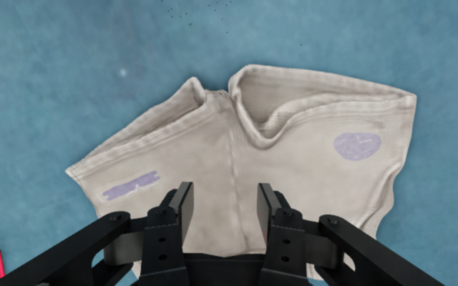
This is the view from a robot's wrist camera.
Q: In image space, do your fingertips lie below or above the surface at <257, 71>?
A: The fingertips appear below the surface at <257, 71> in the 2D image.
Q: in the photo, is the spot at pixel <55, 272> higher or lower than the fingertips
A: In the photo, the spot at pixel <55, 272> appears lower than the fingertips.
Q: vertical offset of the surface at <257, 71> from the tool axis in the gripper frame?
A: It's 3.5 in up.
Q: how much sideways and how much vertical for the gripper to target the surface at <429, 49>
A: Go 8.6 in right and 4.4 in up.
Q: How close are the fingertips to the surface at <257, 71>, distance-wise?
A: It's 6.4 in.
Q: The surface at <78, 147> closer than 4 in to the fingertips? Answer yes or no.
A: No
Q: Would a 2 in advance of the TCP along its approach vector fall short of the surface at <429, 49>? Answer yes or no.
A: Yes
